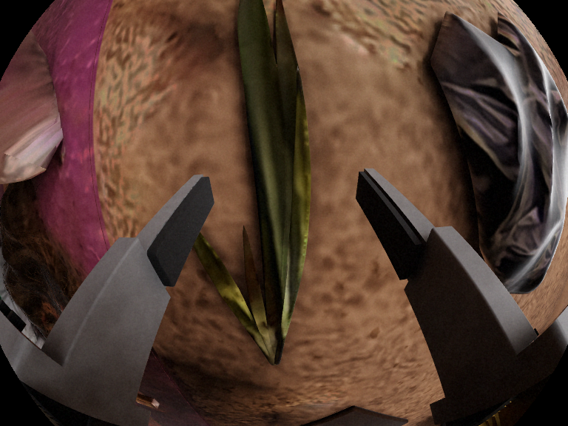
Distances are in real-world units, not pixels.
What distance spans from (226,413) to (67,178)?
0.387 metres

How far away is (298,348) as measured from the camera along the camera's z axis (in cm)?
18.2

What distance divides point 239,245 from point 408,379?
0.305m

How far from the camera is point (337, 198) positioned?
5.79 inches

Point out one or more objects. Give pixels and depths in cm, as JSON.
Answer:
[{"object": "dark grey plastic bag", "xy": [518, 186], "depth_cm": 9.1}, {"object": "green leafy plant cutting", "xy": [276, 168], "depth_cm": 13.5}]

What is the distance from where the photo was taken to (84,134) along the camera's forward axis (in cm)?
13.3

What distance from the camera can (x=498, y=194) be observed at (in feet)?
0.338

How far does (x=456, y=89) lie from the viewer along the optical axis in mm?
104

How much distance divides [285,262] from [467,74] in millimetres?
197

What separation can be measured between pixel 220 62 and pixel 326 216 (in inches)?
5.36

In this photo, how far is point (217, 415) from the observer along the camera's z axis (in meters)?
0.233

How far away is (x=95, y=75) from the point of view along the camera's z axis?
11.9cm

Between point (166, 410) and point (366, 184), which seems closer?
point (366, 184)

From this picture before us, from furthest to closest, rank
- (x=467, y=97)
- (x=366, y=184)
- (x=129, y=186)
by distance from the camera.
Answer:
(x=129, y=186), (x=467, y=97), (x=366, y=184)

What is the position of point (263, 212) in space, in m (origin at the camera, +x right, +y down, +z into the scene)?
(-0.013, 0.000, 0.141)

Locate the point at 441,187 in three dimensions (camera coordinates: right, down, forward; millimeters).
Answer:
(130, -21, 143)

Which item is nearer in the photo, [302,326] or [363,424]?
[302,326]

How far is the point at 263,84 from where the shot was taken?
4.85 inches
